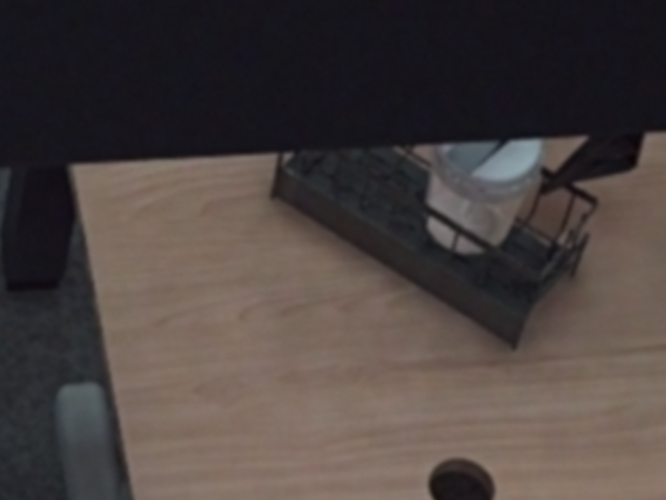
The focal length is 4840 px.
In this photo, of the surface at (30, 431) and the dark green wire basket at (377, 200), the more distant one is the surface at (30, 431).
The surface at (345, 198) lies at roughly 3.73m from the camera.
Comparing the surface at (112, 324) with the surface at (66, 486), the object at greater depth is the surface at (66, 486).
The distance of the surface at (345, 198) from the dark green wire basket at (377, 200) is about 0.03m.
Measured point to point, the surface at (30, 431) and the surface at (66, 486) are 0.06m apart.
